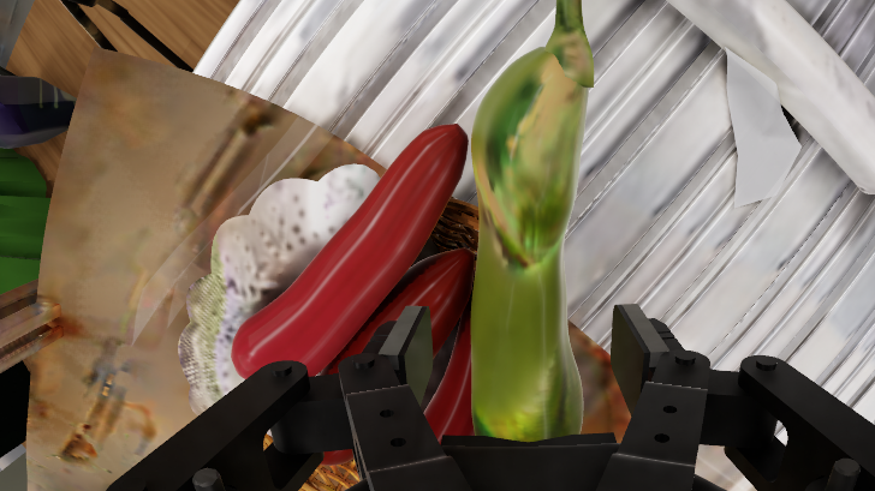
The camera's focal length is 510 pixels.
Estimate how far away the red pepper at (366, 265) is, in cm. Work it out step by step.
Real span ~ 3.3 cm
Edges: (334, 235), (392, 289)
Apparent span = sqrt((392 - 334)**2 + (289 - 235)**2) = 79 px
Distance from the camera = focal length * real span / apparent span = 510 * 3.3 / 79 = 21.3 cm
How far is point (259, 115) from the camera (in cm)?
21.3
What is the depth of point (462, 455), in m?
0.08
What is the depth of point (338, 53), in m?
0.24
